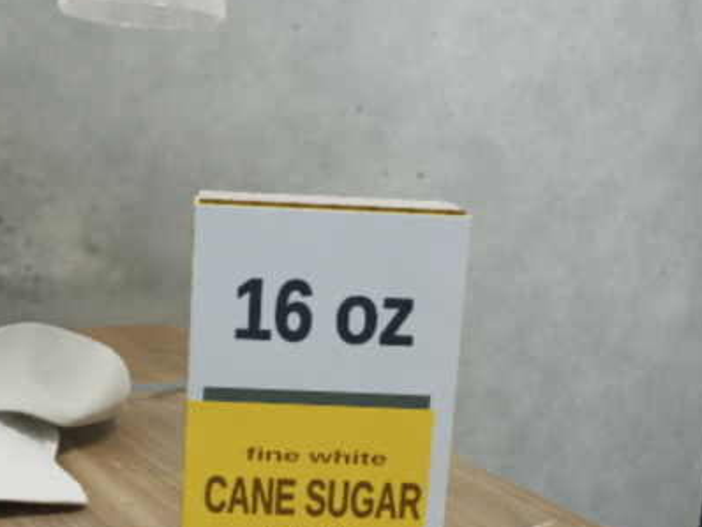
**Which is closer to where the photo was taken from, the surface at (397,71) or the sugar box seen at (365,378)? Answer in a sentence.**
The surface at (397,71) and the sugar box seen at (365,378) differ in depth, and the closer of them is the sugar box seen at (365,378).

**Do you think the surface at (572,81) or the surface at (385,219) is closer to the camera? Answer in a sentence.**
In this photo, of the surface at (572,81) and the surface at (385,219), the one closer to the camera is the surface at (385,219).

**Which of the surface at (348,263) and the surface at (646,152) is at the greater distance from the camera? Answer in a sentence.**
Looking at the surface at (348,263) and the surface at (646,152), the one further back is the surface at (646,152).

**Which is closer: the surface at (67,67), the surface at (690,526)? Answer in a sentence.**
Comparing how far the surface at (67,67) and the surface at (690,526) are from the camera, the nearer is the surface at (67,67).

